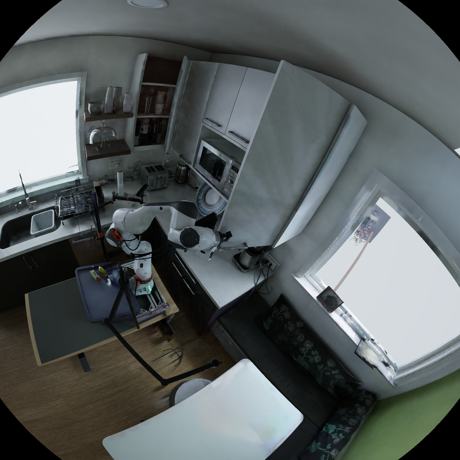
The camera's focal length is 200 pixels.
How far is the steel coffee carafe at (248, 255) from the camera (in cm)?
167.1
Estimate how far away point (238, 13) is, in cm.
41.4
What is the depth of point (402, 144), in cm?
71.9
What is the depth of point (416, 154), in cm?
67.0
